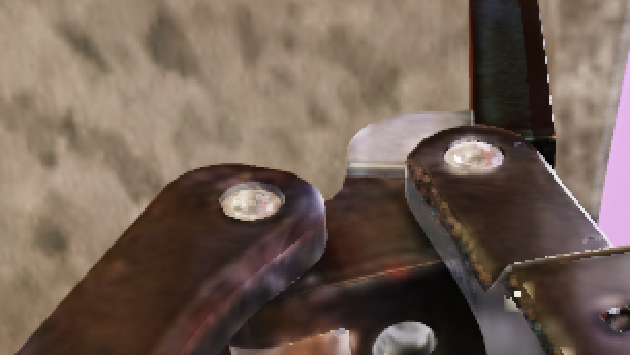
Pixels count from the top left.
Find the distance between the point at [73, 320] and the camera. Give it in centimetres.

It's 10.5 cm away.

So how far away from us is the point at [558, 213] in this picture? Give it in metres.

It's roughly 0.113 m from the lens.

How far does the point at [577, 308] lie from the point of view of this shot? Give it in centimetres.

Estimated at 9.5 cm.

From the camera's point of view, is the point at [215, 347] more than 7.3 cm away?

Yes

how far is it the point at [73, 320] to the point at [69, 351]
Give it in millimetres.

About 4 mm.

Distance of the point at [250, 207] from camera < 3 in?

No

